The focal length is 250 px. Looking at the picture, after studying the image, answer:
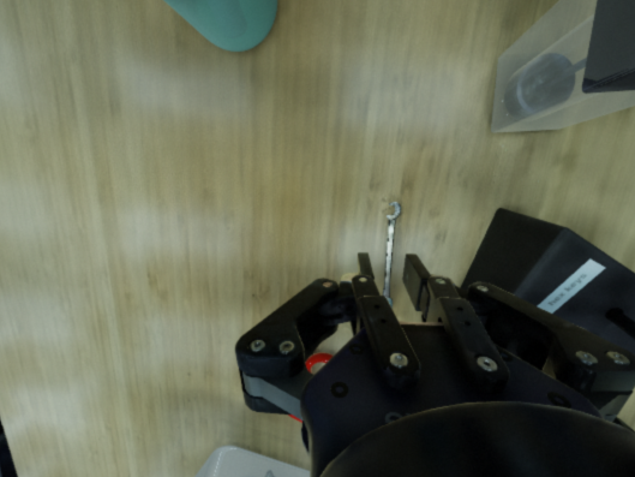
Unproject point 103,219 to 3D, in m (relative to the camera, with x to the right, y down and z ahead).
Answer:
(-0.177, -0.014, 0.222)

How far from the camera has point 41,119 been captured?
0.700 feet

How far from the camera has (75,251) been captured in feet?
0.759

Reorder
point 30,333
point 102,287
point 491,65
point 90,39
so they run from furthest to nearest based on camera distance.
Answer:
1. point 30,333
2. point 102,287
3. point 90,39
4. point 491,65

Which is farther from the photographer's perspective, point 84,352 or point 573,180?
point 84,352

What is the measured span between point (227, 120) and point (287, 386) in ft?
0.606

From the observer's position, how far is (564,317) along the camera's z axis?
0.143 metres

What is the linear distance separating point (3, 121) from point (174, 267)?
170 millimetres

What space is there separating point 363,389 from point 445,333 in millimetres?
42

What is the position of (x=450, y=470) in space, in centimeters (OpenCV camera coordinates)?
(1.9, 3.2, 3.1)

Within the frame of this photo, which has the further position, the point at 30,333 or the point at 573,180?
the point at 30,333

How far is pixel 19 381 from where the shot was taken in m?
0.270

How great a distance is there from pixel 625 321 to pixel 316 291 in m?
0.179

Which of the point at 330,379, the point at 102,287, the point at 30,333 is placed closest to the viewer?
the point at 330,379

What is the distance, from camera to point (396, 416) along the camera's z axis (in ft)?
0.193

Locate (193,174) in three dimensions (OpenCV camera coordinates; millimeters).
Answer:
(-95, -48, 203)

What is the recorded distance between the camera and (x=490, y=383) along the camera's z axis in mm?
62

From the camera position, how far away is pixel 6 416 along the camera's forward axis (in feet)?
0.927

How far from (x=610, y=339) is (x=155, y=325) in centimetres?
35.0

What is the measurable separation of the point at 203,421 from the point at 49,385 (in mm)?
164

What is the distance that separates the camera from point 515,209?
17.2 centimetres

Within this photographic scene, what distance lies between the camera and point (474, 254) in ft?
0.595

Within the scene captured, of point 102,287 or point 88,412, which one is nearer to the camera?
point 102,287
